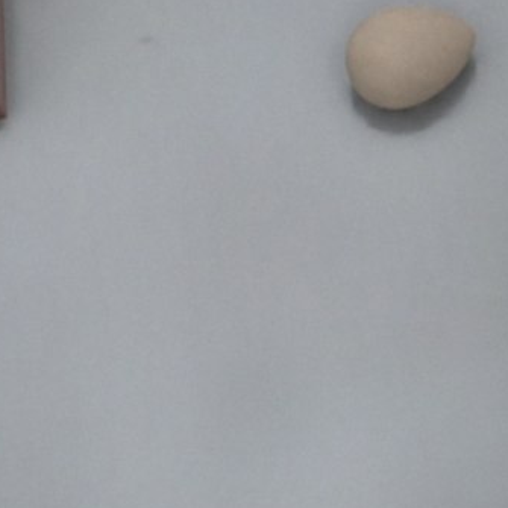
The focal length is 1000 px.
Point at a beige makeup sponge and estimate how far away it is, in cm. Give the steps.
Pixel: (376, 49)
Endpoints: (362, 95), (445, 12)
Apparent size = √((445 - 362)² + (95 - 12)²) = 117 px
Real size ≈ 4.6 cm
Depth = focal length × real size / apparent size = 1000 × 4.6 / 117 = 39.3 cm
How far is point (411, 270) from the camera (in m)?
0.365
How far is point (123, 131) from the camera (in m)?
0.406
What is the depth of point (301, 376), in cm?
34.5
